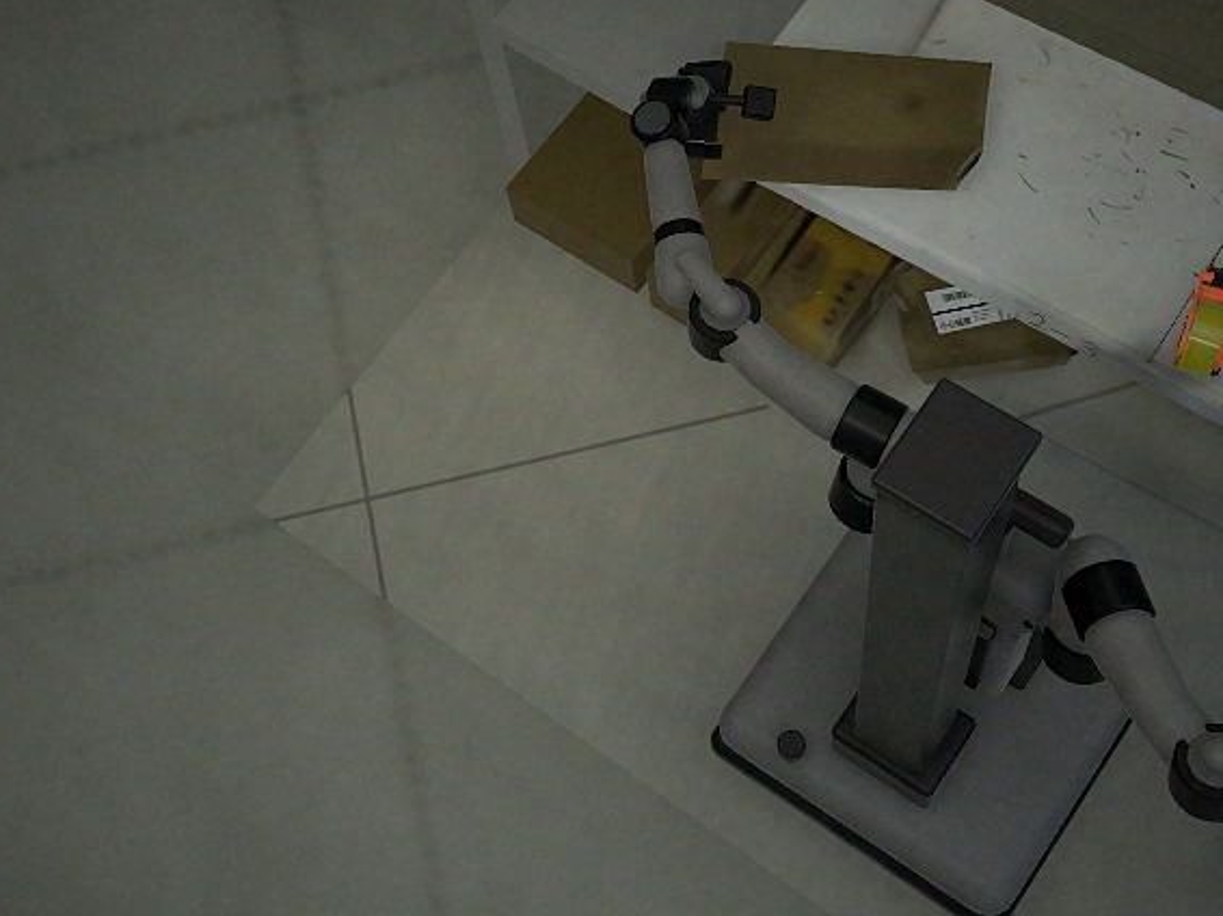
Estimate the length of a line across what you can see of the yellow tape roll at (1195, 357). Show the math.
True size ≈ 9.4 cm
Edges: (1193, 373), (1216, 303)
Size in the image = √((1216 − 1193)² + (373 − 303)²) = 74 px
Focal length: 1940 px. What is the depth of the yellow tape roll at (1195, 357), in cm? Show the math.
Depth = focal length × true size / size in the image = 1940 × 9.4 / 74 = 246.4 cm
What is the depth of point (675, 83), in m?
2.498
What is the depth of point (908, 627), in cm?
209.4
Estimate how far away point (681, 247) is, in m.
2.376
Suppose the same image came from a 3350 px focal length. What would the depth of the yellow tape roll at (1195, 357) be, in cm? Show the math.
Depth = focal length × true size / size in the image = 3350 × 9.4 / 74 = 425.5 cm
